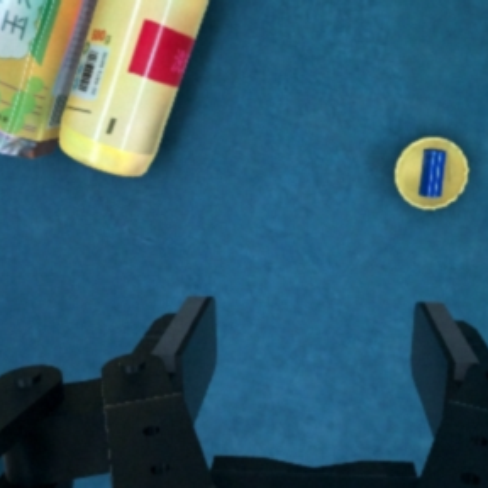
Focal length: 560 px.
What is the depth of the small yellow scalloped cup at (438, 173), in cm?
36.1
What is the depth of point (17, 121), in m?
0.33
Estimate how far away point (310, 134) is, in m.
0.38
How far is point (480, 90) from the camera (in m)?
0.37
